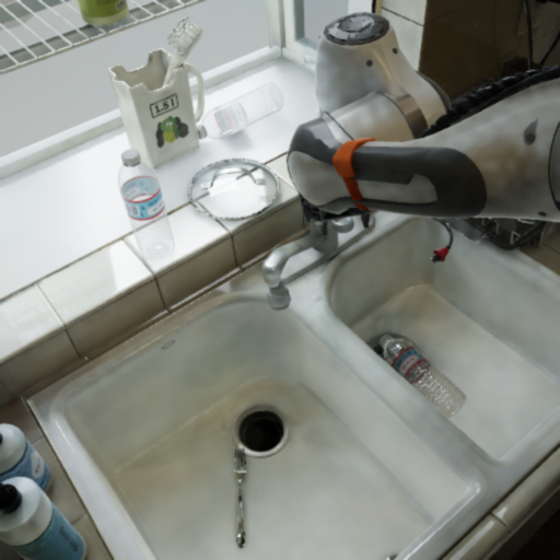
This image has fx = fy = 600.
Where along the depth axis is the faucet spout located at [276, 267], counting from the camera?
about 84.4 centimetres
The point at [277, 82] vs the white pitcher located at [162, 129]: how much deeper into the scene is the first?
about 23.1 centimetres
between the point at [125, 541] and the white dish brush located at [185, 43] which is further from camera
the white dish brush located at [185, 43]
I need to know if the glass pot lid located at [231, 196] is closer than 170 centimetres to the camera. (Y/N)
Y
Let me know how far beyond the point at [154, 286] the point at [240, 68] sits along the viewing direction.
about 37.4 centimetres
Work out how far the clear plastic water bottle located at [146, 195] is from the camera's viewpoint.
about 90.4 centimetres
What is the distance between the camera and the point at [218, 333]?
about 109.3 centimetres
